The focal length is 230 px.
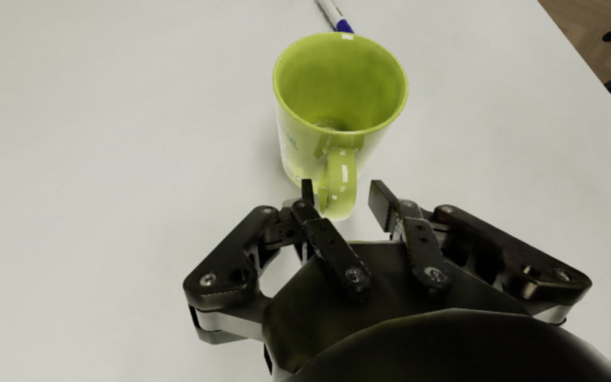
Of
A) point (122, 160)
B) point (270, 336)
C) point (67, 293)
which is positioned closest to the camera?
point (270, 336)

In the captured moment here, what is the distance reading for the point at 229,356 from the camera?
16.4 centimetres

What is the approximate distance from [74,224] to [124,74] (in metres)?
0.17

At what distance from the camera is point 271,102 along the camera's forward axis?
0.25m

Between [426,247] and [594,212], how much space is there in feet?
0.88

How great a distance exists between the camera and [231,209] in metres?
0.20

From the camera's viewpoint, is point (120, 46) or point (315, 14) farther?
point (315, 14)

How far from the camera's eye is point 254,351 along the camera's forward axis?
166mm

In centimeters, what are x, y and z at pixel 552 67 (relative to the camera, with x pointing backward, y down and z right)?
(-29.4, -15.9, 31.7)

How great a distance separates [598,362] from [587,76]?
0.44 m

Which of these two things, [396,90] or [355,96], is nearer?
[396,90]

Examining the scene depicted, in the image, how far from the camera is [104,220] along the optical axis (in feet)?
0.65

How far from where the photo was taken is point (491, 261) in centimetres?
10.6

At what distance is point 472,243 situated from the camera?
113 mm

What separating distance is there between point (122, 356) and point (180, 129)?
0.19 meters

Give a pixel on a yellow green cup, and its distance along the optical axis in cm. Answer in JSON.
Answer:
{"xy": [335, 138], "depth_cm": 12.9}

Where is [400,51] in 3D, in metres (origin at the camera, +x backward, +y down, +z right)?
(-0.293, -0.179, 0.122)

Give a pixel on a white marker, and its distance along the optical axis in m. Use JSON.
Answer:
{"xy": [336, 12], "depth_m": 0.293}

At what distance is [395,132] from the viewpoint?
245mm
